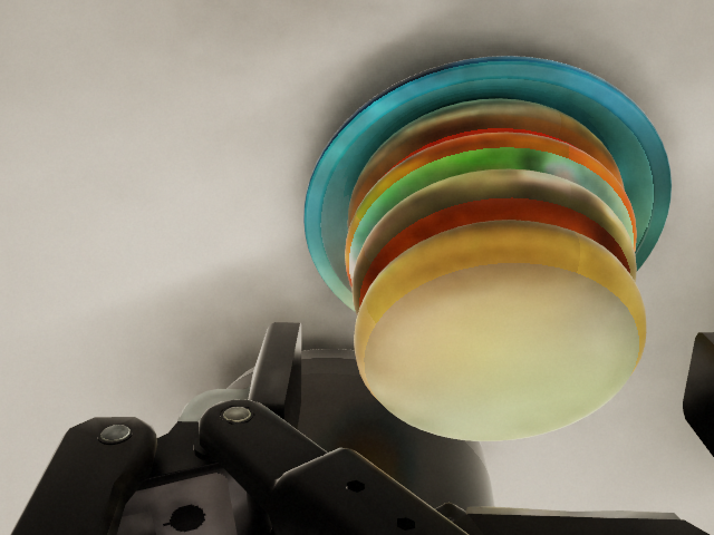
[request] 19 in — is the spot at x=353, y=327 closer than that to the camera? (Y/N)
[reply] Y
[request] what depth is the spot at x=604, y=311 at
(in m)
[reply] 0.142 m
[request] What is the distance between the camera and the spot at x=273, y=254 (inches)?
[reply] 8.8 in
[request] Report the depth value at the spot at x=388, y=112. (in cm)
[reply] 17.4 cm
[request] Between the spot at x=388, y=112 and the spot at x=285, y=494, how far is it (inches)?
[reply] 4.2 in
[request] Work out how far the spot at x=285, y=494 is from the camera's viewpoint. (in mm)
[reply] 94 mm
